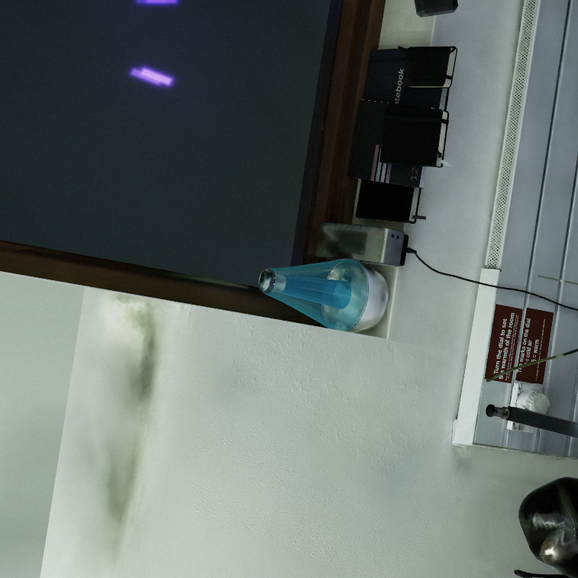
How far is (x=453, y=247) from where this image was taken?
455.2 cm

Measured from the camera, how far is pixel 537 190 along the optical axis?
4593 millimetres

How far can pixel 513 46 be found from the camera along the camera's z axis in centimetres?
461.0

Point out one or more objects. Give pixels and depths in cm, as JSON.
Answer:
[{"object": "black notebook", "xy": [431, 59], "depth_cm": 443.7}, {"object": "black book", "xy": [416, 148], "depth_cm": 441.8}, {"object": "humidifier", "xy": [347, 295], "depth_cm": 442.8}]

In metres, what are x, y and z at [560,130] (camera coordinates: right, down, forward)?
(0.463, -0.271, 4.617)

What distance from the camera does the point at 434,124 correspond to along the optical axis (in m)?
4.388

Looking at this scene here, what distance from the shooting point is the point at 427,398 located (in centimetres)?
453.6

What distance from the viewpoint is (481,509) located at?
462.3 cm

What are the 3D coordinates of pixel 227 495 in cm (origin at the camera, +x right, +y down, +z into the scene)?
(-9.8, 33.0, 430.2)

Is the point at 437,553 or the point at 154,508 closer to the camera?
the point at 154,508

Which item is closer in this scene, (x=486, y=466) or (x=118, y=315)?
(x=118, y=315)

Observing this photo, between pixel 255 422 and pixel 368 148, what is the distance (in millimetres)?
534

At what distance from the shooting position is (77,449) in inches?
162.51

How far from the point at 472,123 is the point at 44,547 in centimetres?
106.5

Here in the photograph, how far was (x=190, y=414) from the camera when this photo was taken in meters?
4.250

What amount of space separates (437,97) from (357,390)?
0.500 m

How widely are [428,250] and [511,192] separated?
0.578ft
